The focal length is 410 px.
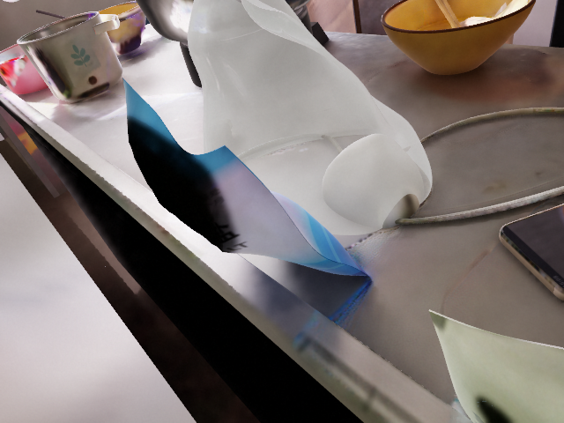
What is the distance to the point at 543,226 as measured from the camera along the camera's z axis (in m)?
0.32

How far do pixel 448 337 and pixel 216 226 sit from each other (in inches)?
4.81

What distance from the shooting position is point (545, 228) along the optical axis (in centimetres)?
31.4

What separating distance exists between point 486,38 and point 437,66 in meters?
0.07

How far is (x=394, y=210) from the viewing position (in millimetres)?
363

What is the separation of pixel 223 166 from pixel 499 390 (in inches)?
5.27

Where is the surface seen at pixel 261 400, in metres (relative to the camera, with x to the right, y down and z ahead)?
(-0.034, 0.308, 0.668)

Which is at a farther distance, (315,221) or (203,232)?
(315,221)

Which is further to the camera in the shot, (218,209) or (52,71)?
(52,71)

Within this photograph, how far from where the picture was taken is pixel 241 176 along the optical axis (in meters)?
0.19

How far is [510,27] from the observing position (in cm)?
48.4

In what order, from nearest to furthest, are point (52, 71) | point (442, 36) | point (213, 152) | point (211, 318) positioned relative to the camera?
point (213, 152) < point (442, 36) < point (211, 318) < point (52, 71)

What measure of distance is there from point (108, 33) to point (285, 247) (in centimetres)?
103.5

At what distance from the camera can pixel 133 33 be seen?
42.32 inches

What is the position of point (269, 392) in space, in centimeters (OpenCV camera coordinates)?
(-1.7, 24.2, 54.7)

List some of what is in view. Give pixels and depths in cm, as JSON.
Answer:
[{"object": "silver-grey pot", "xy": [82, 38], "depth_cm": 81.8}, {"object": "off-white cord", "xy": [493, 208], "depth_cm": 34.9}, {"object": "plastic packaging bag", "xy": [226, 218], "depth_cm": 20.3}]

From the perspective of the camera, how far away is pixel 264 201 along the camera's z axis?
0.656 ft

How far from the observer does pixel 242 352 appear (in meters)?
0.51
